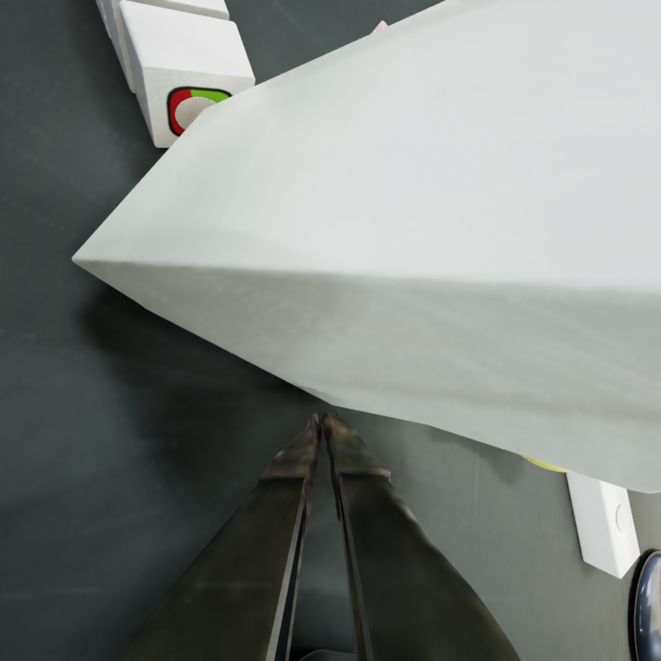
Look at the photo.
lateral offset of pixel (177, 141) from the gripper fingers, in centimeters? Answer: left 5.0
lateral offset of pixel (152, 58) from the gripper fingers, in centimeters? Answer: left 5.3
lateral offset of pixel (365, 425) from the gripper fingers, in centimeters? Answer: right 2.2
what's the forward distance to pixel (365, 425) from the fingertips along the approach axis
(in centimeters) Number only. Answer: 2.8
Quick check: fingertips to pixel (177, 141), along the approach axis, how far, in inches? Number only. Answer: 2.2
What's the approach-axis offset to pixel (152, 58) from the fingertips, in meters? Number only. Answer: 0.059
